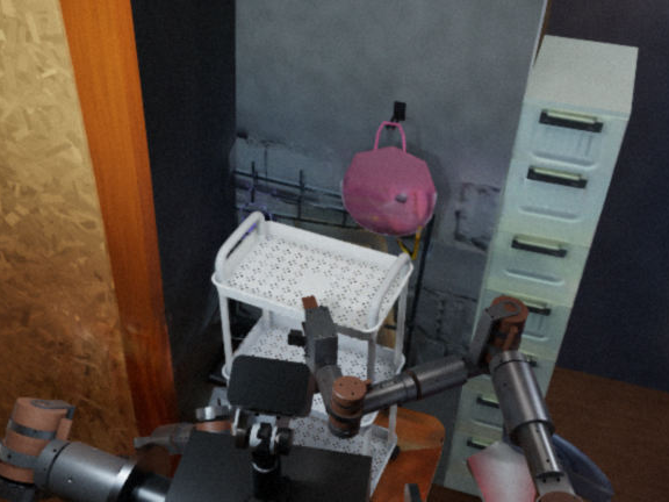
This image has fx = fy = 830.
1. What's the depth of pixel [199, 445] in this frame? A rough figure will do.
Roughly 127 cm
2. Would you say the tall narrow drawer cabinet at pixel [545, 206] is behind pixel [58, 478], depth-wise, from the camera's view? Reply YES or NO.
YES
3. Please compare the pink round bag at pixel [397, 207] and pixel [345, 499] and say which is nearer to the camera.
Pixel [345, 499]
